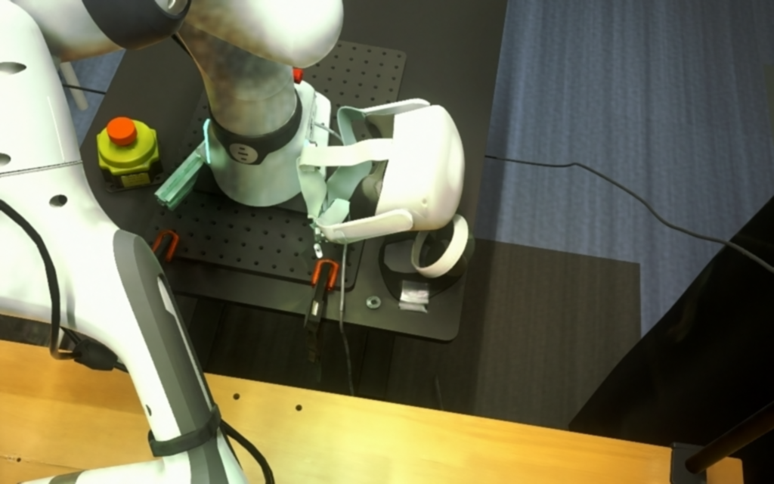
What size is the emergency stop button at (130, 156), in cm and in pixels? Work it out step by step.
Physical size ≈ 10.9 cm
Edges: (123, 117), (136, 188)
Size in the image = √((136 − 123)² + (188 − 117)²) = 72 px
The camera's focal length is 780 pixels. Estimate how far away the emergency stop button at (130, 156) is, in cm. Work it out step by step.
Distance = focal length × physical size ÷ size in the image = 780 × 10.9 ÷ 72 = 118.1 cm
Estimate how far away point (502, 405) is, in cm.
189.7
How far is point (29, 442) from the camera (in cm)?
94.7
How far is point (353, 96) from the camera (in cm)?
125.3
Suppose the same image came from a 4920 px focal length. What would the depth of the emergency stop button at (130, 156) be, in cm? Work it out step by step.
Distance = focal length × physical size ÷ size in the image = 4920 × 10.9 ÷ 72 = 744.8 cm
